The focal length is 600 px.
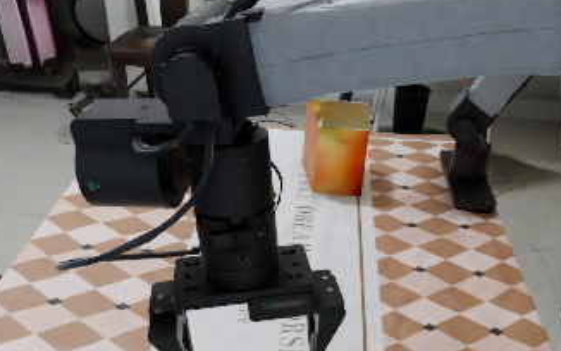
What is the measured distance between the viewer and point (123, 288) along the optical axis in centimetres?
78.8

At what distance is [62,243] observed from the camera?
2.872 ft

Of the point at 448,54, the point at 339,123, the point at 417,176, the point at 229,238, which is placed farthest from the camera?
the point at 417,176

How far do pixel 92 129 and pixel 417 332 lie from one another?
0.482 metres

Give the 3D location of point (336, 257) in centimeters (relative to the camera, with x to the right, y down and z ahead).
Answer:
(8.2, 12.0, 86.4)

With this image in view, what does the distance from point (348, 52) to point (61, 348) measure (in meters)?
0.518

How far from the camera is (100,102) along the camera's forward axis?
1.423 feet

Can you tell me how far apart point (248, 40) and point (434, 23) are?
0.331 feet

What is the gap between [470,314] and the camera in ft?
2.482

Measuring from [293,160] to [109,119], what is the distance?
2.414 ft

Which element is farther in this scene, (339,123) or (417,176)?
(417,176)

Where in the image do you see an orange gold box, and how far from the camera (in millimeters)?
(339,145), 982 millimeters

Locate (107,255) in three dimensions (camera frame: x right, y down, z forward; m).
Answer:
(-0.105, 0.050, 0.375)

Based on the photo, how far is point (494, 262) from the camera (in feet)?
2.807

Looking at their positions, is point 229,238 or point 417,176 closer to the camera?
point 229,238

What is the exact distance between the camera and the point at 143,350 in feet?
2.258

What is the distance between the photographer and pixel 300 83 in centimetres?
35.8

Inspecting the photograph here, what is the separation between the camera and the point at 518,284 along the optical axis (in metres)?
0.808
